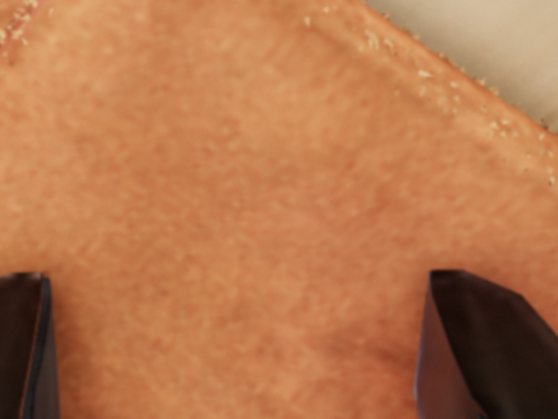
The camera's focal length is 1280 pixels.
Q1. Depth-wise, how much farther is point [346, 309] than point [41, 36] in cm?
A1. ~2.7 cm

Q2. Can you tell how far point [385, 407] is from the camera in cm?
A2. ~18.9 cm

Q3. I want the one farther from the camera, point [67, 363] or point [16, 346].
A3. point [67, 363]

